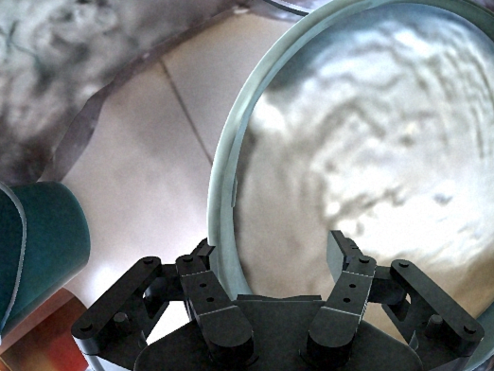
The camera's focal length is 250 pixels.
### Do you know how far the fingertips are from pixel x=490, y=242? Say it as you would aloud.
one hundred ninety-nine millimetres

### Please report the left/right offset of pixel x=393, y=214 from the gripper. Say it as you would aloud.
right by eighty millimetres

### Pixel x=393, y=214: how far in front of the fingers, along the direction the hand points? Say it as you would aloud.
thirteen millimetres

